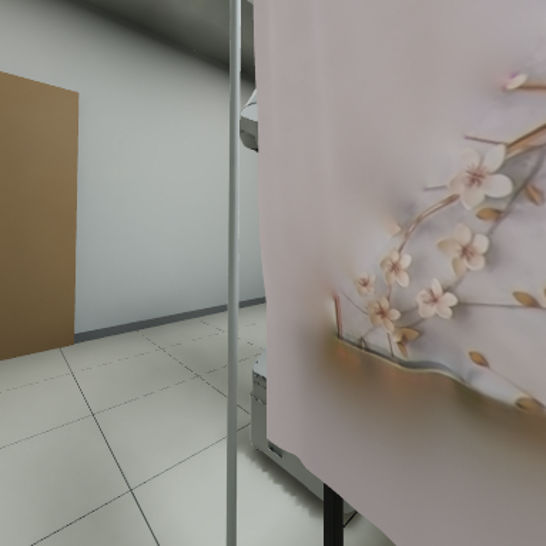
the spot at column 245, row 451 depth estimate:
140cm.
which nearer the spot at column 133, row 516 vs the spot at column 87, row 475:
The spot at column 133, row 516.
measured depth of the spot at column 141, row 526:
111cm.
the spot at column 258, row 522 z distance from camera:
110cm.
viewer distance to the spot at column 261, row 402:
129cm.
